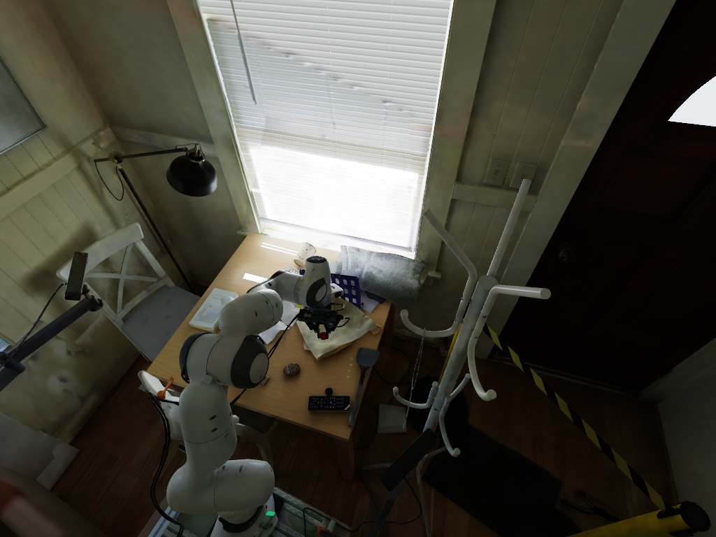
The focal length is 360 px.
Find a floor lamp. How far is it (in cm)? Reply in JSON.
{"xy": [182, 177], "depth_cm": 151.3}
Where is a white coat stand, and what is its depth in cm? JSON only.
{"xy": [482, 305], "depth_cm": 74.5}
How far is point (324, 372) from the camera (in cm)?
151.7
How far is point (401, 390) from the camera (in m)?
2.225
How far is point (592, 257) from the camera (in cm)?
159.0
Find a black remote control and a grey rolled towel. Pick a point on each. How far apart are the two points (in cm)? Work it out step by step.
Black remote control: at (319, 401), depth ≈ 140.8 cm
Grey rolled towel: at (385, 277), depth ≈ 175.1 cm
Difference across the image ≈ 55.0 cm
Depth difference = 175.1 - 140.8 = 34.3 cm
Distance = sqrt(difference across the image^2 + depth difference^2) = sqrt(55.0^2 + 34.3^2) = 64.8 cm
